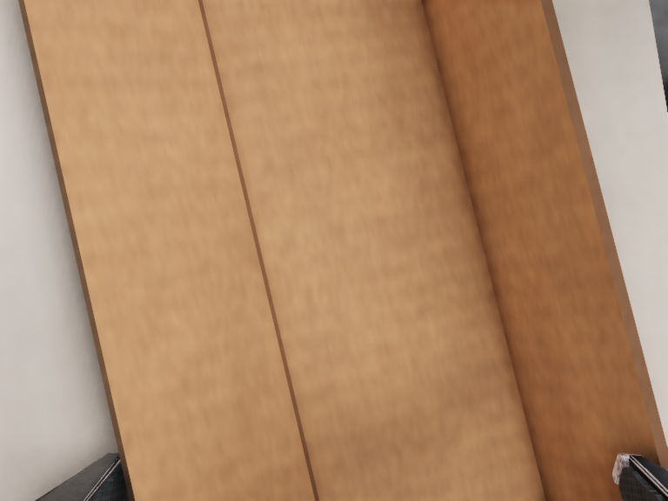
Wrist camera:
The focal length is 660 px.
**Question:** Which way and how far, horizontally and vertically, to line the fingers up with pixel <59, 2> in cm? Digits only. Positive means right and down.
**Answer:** [-5.3, -6.9]

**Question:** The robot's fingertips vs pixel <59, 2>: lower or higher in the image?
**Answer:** lower

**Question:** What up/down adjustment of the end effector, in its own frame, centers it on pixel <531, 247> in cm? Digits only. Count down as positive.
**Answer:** -2.6

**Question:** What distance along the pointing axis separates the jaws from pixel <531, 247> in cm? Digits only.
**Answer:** 3.0

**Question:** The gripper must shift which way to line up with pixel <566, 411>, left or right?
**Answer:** right

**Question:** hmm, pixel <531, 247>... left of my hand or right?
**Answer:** right

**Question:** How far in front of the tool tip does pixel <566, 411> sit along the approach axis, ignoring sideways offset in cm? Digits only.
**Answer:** 1.5

